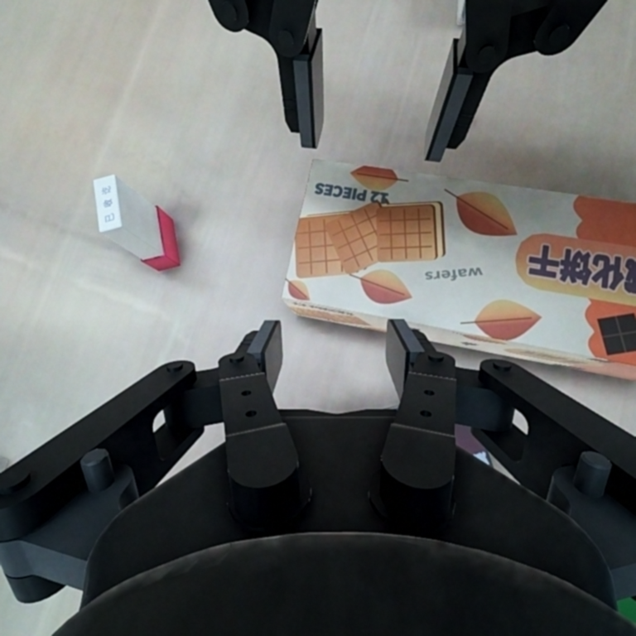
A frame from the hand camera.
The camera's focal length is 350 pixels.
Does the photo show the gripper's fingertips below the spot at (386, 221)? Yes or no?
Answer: yes
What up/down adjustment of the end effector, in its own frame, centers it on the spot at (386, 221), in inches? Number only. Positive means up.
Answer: +1.9
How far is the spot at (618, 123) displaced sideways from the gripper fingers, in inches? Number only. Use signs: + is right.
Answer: +7.9
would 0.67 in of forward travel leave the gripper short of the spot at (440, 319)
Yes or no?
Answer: yes
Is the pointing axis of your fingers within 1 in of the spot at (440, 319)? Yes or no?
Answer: no
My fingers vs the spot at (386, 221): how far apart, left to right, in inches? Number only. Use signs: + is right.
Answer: +1.1
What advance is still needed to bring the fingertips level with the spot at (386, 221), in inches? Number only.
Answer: 2.3
